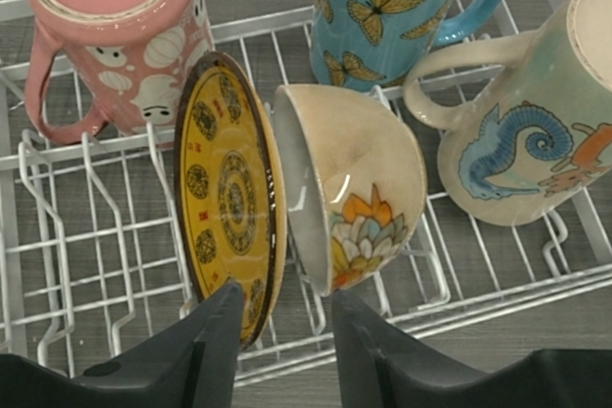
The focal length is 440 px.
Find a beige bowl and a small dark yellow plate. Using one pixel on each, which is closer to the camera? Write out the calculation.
Beige bowl: at (357, 178), depth ≈ 18.9 cm
Small dark yellow plate: at (228, 186), depth ≈ 24.4 cm
Compare the depths: 18.9 < 24.4
Closer: beige bowl
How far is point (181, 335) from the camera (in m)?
0.095
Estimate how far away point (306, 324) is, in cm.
33.6
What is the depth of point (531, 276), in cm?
30.5
